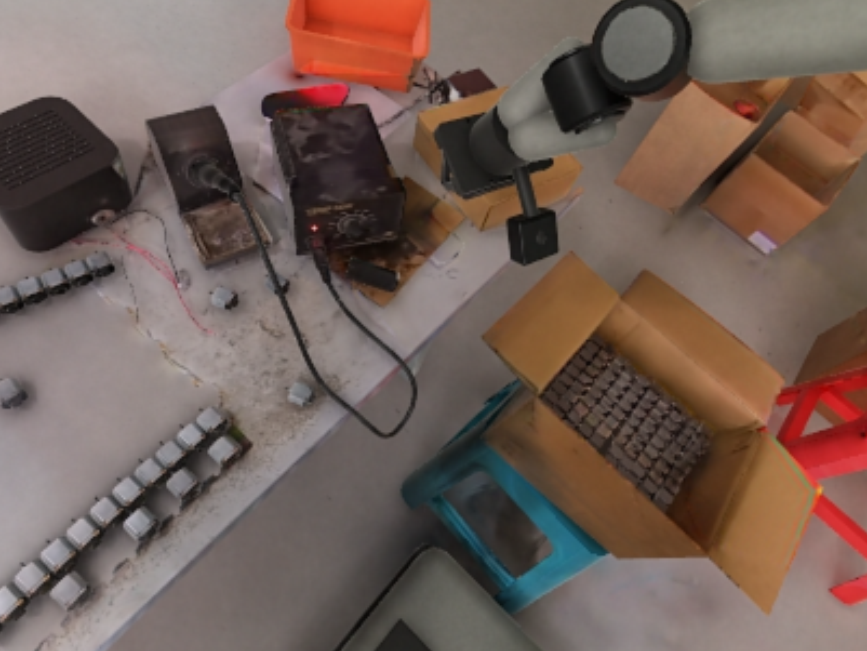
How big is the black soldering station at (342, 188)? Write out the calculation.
True span ≈ 16.1 cm
Opposite edges: (322, 106), (356, 246)
Apparent span = √((356 − 322)² + (246 − 106)²) = 144 px
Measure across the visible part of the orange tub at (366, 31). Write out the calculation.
True span ≈ 18.4 cm
Opposite edges: (285, 15), (430, 47)
Apparent span = √((430 − 285)² + (47 − 15)²) = 148 px
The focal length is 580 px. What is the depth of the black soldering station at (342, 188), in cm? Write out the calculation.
Distance = focal length × true span / apparent span = 580 × 16.1 / 144 = 64.8 cm
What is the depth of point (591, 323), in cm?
84.8
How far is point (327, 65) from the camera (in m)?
0.768
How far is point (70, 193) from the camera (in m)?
0.543
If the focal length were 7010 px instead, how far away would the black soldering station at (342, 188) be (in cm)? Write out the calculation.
Distance = focal length × true span / apparent span = 7010 × 16.1 / 144 = 783.8 cm
